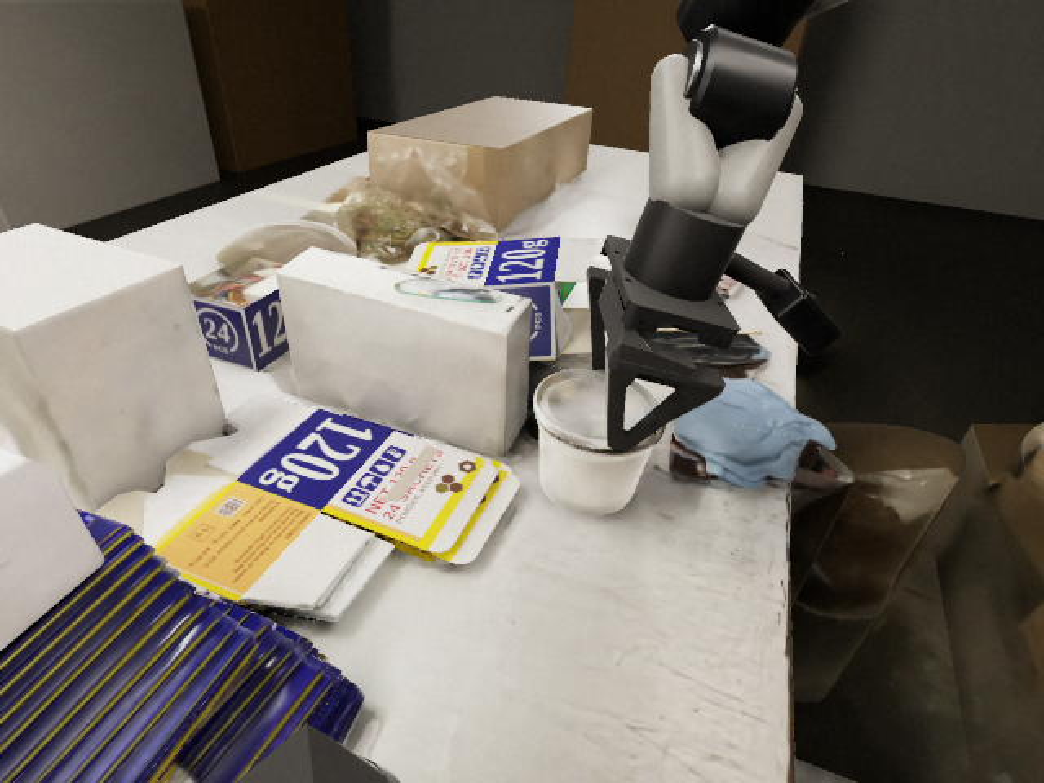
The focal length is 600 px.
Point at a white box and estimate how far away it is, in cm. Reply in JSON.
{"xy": [462, 359], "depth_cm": 44.9}
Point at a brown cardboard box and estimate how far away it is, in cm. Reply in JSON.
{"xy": [493, 176], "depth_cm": 85.1}
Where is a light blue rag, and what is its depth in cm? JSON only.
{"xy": [759, 424], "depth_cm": 52.7}
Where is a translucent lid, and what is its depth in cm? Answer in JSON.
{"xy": [581, 420], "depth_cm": 40.4}
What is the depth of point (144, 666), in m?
0.235
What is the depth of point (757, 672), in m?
0.350
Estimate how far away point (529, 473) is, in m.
0.480
